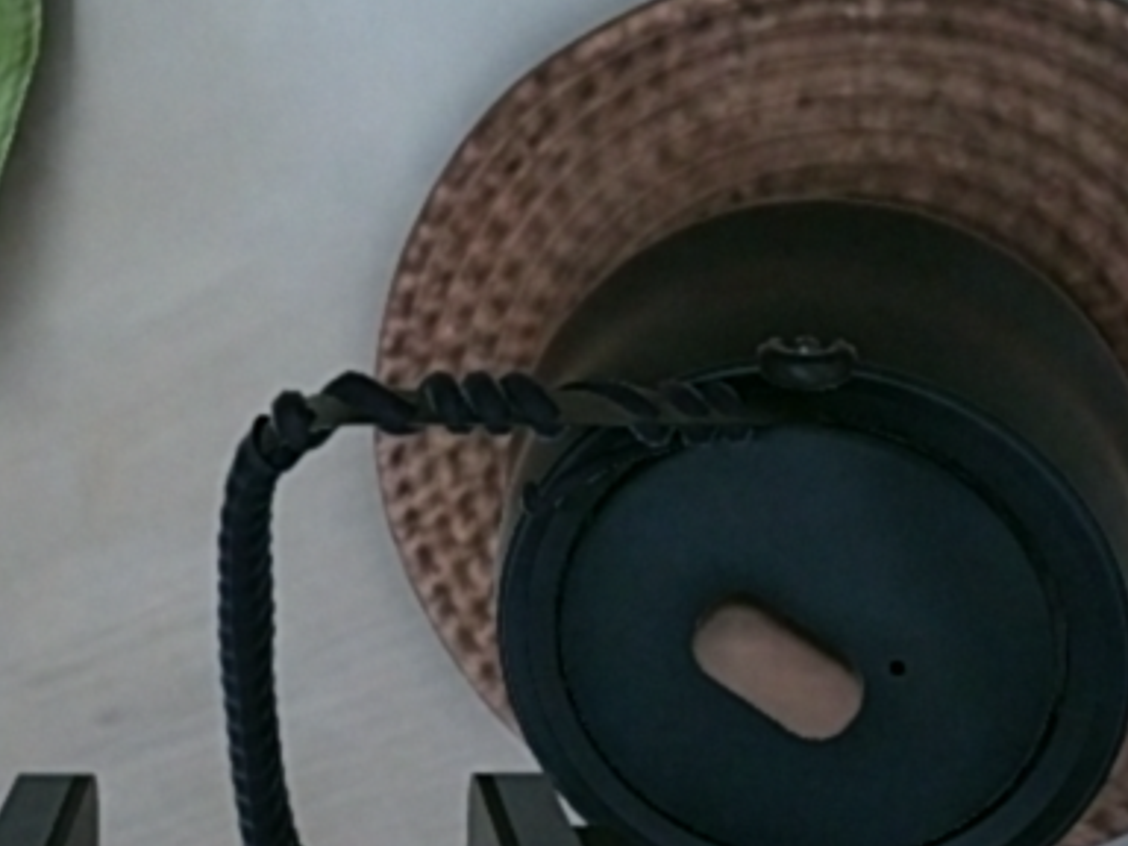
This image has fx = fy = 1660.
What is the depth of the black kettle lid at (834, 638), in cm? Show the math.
Actual span ≈ 6.1 cm
Endpoints: (561, 638), (1057, 638)
Span in the image = 1057 - 561 = 496 px
Distance = focal length × actual span / span in the image = 1660 × 6.1 / 496 = 20.4 cm
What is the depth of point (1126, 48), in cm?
24.3
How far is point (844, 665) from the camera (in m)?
0.204
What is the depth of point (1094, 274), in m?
0.252
